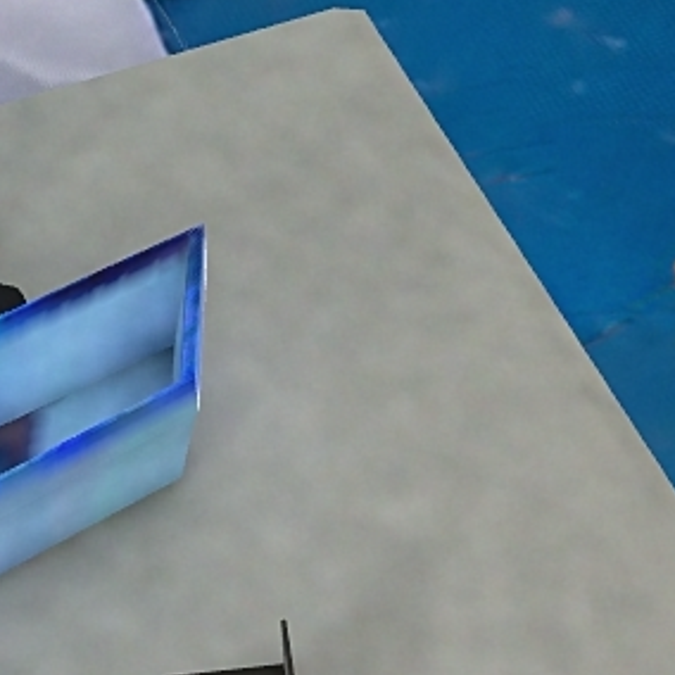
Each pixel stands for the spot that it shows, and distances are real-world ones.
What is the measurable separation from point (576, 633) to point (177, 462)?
9.98 inches

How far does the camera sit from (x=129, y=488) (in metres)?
2.029

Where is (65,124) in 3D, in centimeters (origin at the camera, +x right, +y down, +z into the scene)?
(-17.4, -13.6, 227.5)

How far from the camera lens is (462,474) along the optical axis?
204.9cm

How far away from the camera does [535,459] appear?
2.055 meters

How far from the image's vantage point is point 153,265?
2.081 metres

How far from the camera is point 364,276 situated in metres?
2.167

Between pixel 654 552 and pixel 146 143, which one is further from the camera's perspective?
pixel 146 143

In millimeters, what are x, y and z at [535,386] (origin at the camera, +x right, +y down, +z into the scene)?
(116, 29, 2097)

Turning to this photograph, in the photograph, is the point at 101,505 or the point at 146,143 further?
the point at 146,143

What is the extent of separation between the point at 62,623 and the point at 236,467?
0.150m

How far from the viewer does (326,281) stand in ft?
7.102

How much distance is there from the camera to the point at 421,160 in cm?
223.9

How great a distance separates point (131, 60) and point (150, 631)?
1576 millimetres

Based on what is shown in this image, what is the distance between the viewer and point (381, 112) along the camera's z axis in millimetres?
2272

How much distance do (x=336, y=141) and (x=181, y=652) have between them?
0.426 m

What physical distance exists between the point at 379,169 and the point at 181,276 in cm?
19.2

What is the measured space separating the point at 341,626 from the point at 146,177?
0.392 meters

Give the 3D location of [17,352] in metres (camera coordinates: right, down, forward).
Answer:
(-0.185, 0.009, 2.059)

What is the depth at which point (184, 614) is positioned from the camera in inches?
77.99
